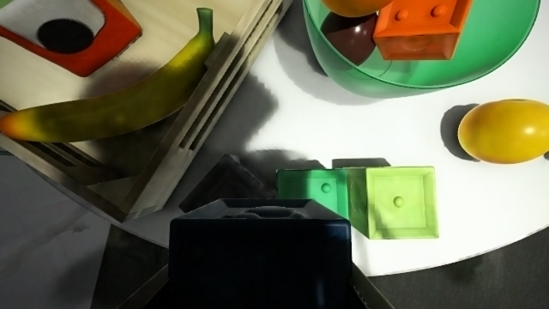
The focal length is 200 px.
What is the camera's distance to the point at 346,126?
207 mm

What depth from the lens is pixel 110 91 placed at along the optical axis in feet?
0.669

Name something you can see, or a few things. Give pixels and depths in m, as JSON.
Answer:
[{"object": "light green cube", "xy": [411, 191], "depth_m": 0.153}, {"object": "yellow banana", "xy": [102, 113], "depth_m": 0.164}]

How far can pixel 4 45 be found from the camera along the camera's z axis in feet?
0.681

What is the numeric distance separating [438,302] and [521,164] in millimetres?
1091

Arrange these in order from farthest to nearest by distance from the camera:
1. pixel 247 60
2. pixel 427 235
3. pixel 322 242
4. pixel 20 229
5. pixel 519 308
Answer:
pixel 519 308, pixel 20 229, pixel 247 60, pixel 427 235, pixel 322 242

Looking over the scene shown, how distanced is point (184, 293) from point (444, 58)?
0.237 meters

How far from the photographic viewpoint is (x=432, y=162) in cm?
20.4

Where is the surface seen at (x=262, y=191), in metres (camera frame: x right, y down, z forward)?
(-0.009, 0.028, 0.150)

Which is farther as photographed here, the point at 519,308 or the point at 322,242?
the point at 519,308

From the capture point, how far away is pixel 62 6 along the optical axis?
14.6cm

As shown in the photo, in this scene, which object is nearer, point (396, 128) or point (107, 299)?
point (396, 128)

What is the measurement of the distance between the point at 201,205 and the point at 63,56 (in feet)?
0.593

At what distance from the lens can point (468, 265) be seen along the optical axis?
0.914 metres

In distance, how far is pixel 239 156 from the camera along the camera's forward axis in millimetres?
205

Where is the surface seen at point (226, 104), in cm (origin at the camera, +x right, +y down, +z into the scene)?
(-5.0, -5.2, 20.5)

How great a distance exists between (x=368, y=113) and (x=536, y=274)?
1443 millimetres

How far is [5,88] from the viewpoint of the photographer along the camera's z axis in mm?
204
